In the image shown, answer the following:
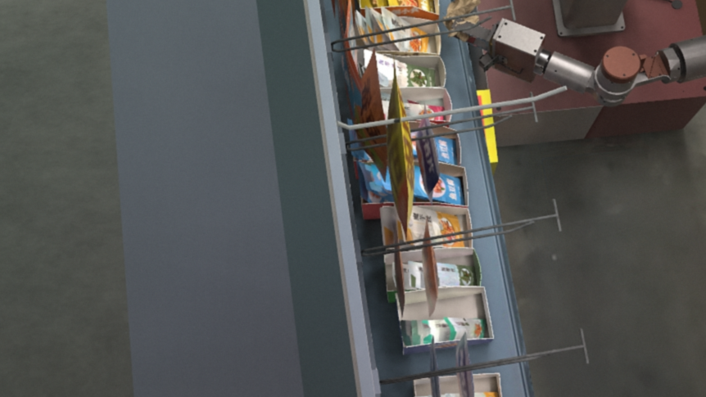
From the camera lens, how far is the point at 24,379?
99.30 inches

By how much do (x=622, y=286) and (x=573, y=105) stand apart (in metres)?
0.541

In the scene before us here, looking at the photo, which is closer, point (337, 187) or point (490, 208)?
point (337, 187)

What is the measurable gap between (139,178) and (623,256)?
1.569 meters

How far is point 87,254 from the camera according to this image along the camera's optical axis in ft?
8.564

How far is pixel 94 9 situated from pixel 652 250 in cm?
181.1

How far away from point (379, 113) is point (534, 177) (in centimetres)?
131.1

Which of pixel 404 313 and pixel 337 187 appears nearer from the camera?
pixel 337 187

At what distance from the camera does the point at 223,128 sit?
143.4 cm

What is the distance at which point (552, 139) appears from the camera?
256.6cm

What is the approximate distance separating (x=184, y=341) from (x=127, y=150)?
31.7 centimetres

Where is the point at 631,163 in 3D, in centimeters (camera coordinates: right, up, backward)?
(80.0, 10.1, -260.6)

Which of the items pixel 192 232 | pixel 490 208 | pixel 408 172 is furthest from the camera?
pixel 490 208

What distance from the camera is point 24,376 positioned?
8.283ft

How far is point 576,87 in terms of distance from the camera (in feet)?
5.380

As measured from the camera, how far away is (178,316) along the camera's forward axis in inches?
53.44

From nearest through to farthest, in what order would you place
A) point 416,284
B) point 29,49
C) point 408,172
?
point 408,172
point 416,284
point 29,49

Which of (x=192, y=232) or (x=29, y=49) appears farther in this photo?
(x=29, y=49)

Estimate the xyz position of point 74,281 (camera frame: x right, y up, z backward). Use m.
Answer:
(-0.789, -0.234, -2.591)

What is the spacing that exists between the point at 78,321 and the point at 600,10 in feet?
5.377

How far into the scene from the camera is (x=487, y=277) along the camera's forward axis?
1704 mm

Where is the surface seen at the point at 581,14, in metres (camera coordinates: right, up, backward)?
(0.580, 0.468, -2.309)

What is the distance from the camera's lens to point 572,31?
2.387 m
